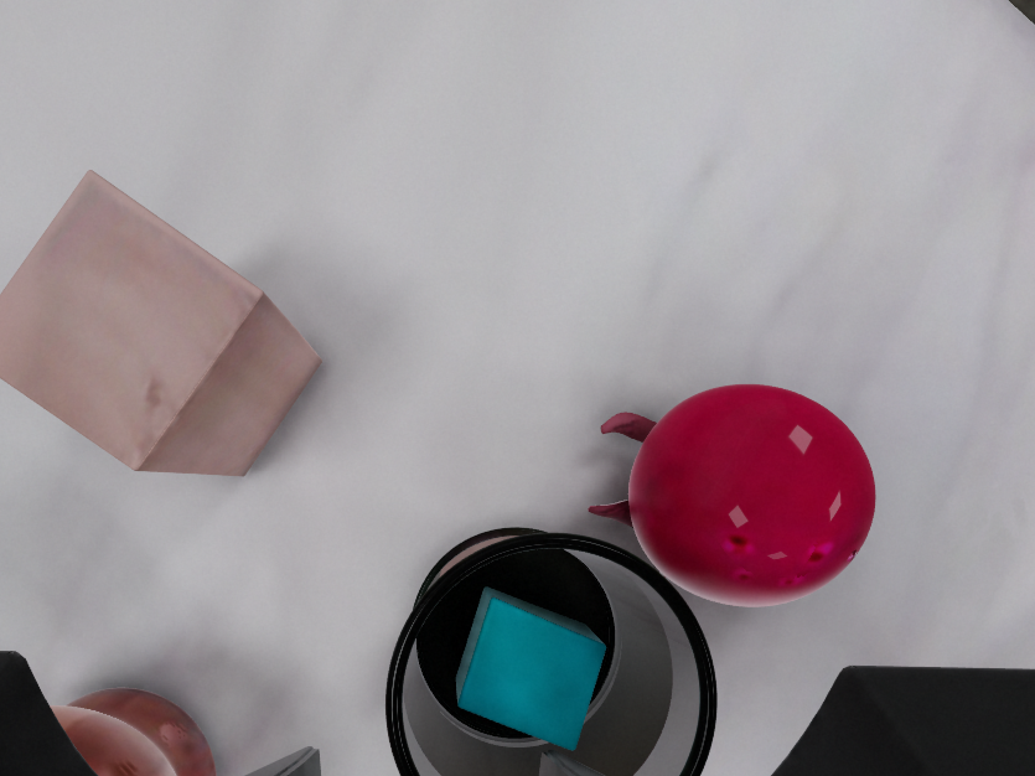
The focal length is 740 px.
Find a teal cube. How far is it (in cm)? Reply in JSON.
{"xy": [534, 683], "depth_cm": 25.5}
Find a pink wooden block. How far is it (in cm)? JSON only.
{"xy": [176, 370], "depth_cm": 19.9}
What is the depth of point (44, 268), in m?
0.200
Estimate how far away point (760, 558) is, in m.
0.232
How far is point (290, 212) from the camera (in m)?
0.306
